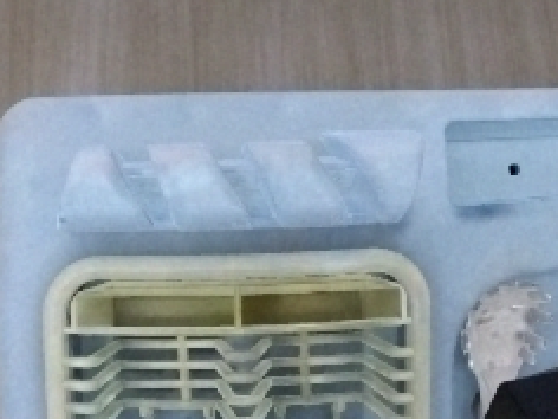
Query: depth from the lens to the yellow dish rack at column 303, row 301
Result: 23.2 centimetres
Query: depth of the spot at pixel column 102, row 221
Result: 18.6 centimetres
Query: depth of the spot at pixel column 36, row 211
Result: 19.2 centimetres
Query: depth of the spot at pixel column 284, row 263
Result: 19.1 centimetres
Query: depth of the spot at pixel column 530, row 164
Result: 24.7 centimetres
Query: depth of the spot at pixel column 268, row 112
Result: 20.0 centimetres
